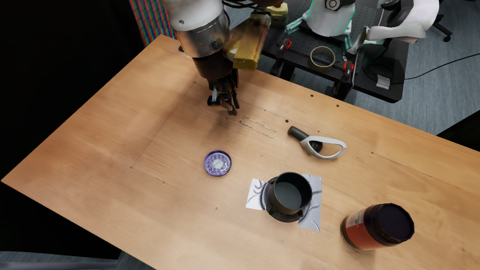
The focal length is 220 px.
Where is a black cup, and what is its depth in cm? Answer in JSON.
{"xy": [306, 190], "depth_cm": 47.4}
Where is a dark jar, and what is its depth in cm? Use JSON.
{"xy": [380, 223], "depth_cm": 36.4}
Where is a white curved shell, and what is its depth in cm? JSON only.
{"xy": [415, 19], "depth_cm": 59.5}
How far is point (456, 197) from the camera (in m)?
0.54
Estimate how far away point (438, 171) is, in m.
0.57
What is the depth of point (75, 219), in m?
0.45
